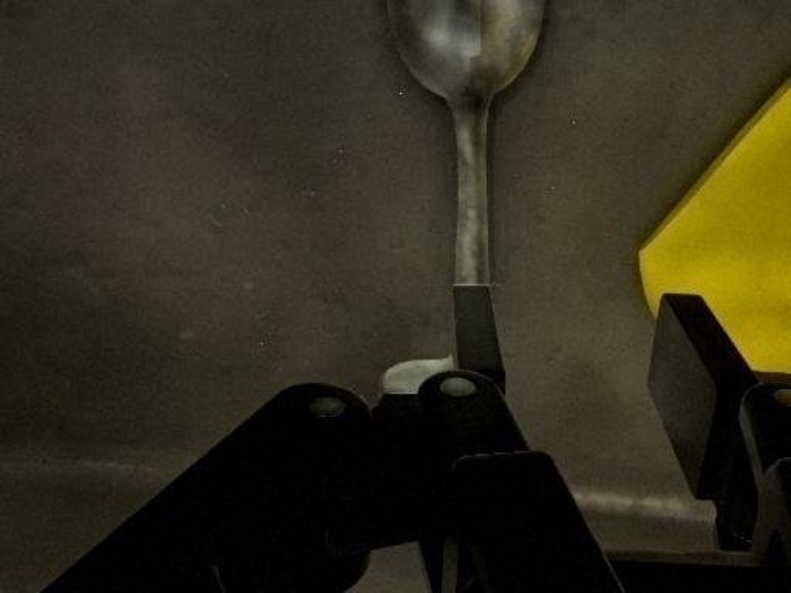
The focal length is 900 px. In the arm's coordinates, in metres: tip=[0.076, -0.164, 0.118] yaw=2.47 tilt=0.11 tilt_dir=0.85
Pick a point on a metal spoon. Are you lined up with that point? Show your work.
Metal spoon: at (451, 42)
Going straight down, the gripper lands at: (528, 168)
Gap right in the picture ≈ -0.022 m
Gap up in the picture ≈ 0.036 m
Picture right, in the arm's axes = (cos(yaw), sin(yaw)) = (cos(2.47), sin(2.47)) = (-0.783, 0.622)
Picture up, in the arm's axes = (-sin(yaw), cos(yaw)) = (-0.622, -0.783)
Move = gap right * picture right + gap up * picture up = -0.022 * (-0.783, 0.622) + 0.036 * (-0.622, -0.783) = (-0.005, -0.042) m
Goal = tip + move = (0.076, -0.164) + (-0.005, -0.042) = (0.071, -0.206) m
Distance to move = sqrt((-0.005)^2 + (-0.042)^2) = 0.042 m
Lined up (within 0.02 m)? 0.042 >= 0.02, so no
